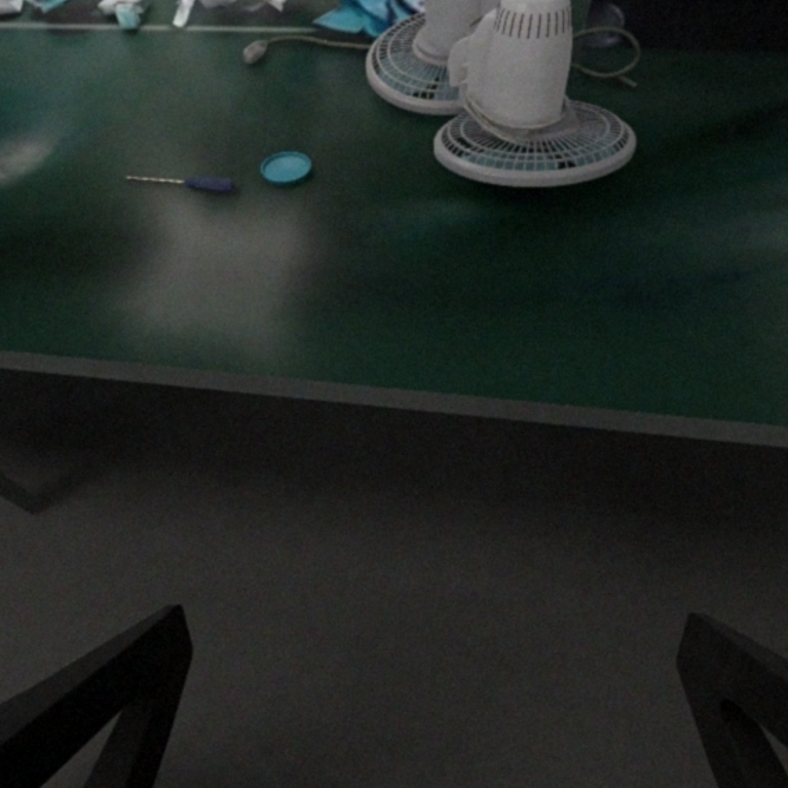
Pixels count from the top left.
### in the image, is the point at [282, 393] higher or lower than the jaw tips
The point at [282, 393] is higher in the image.

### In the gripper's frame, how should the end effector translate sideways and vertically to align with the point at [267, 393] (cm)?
It's 13.9cm left and 9.2cm down.

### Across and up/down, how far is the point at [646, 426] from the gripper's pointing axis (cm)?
The gripper should go 19.7cm right and 10.3cm down.

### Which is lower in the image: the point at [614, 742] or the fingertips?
The point at [614, 742] is lower in the image.

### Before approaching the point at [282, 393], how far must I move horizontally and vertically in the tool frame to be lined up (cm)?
Move 12.4cm left and 9.1cm down.

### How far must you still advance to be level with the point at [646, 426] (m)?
0.341m from the fingertips.

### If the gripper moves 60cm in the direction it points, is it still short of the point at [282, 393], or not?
No.

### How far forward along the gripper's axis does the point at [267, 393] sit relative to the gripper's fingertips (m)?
Still 0.375m.

